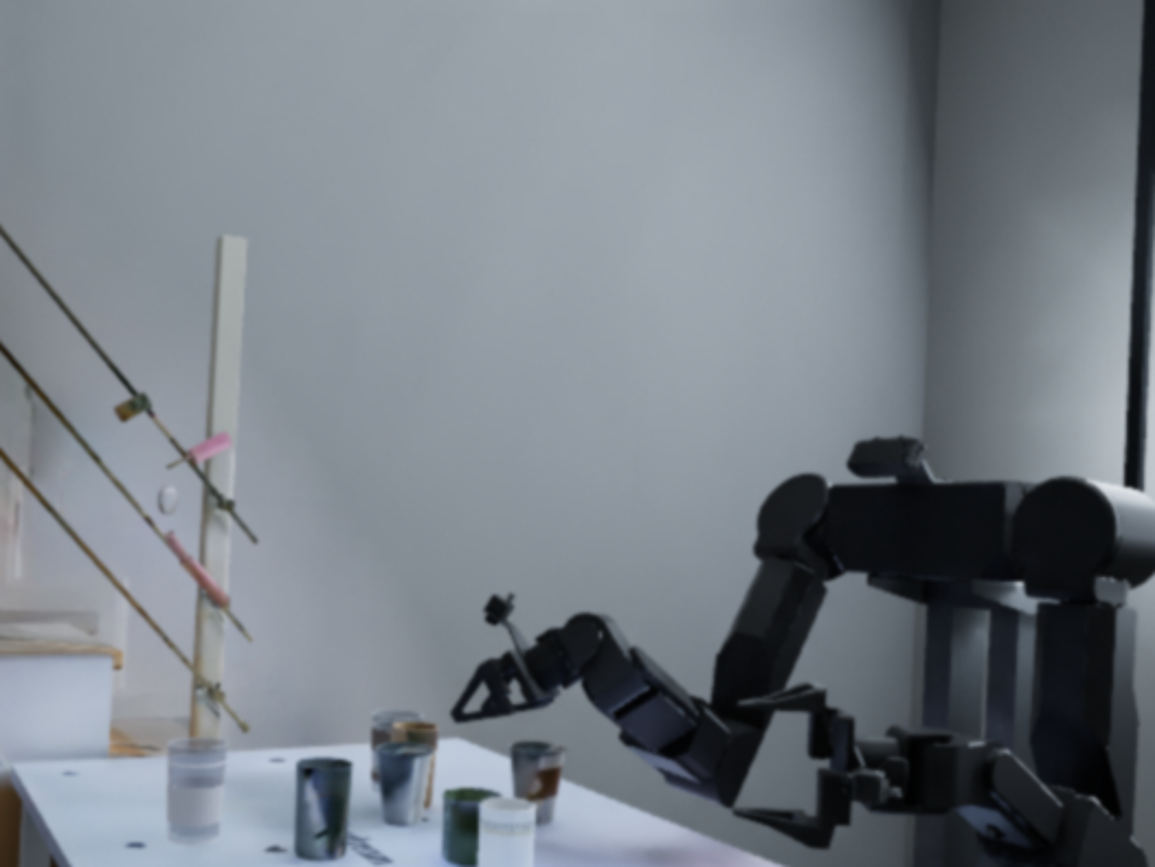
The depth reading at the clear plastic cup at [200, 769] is 1.4 meters.
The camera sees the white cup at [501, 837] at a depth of 1.2 meters.
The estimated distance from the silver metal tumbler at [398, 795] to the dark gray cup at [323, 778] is 0.2 meters.
